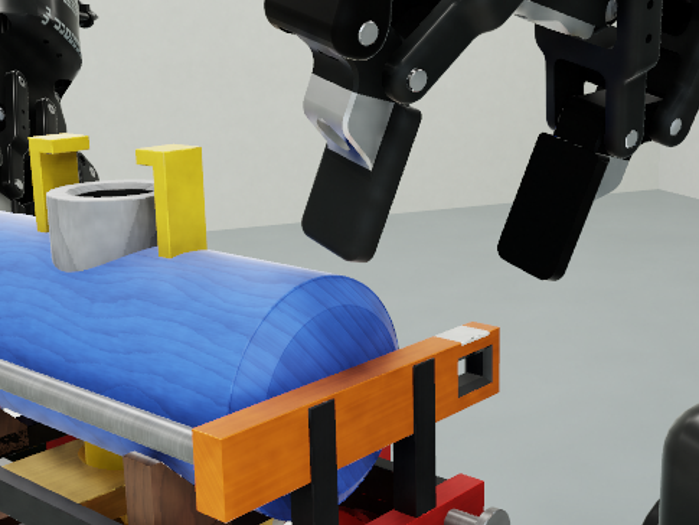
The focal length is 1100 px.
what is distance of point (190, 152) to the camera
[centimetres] about 31 centimeters
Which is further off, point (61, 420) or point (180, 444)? point (61, 420)
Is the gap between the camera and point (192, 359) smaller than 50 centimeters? yes
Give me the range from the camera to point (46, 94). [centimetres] about 56 centimeters
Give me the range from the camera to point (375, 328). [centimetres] about 29 centimeters
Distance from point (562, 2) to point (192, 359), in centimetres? about 13 centimeters
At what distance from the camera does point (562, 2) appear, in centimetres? about 26 centimeters
